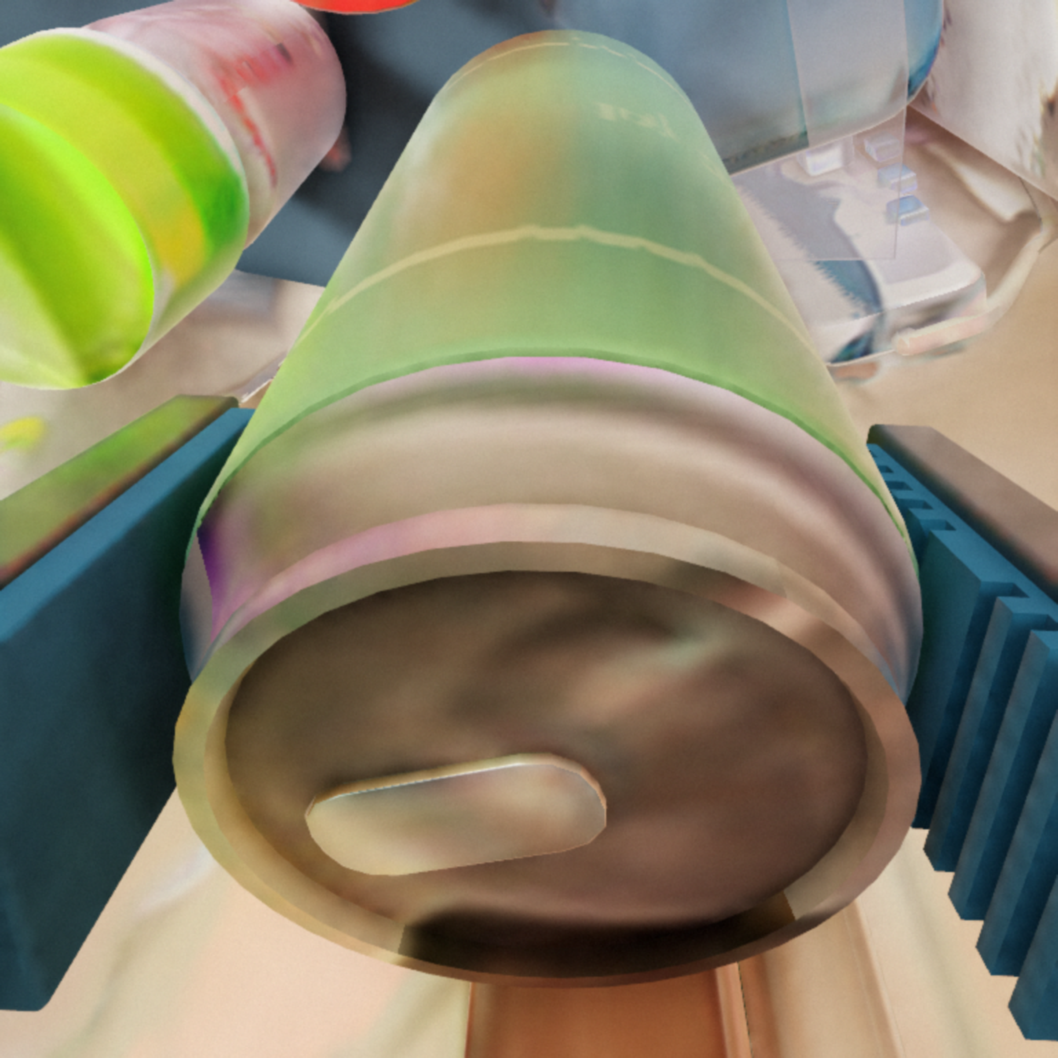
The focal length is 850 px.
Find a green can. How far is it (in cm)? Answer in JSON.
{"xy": [624, 663], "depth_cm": 4.8}
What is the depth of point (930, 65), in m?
0.190
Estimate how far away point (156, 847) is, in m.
0.139
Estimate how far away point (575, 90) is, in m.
0.099
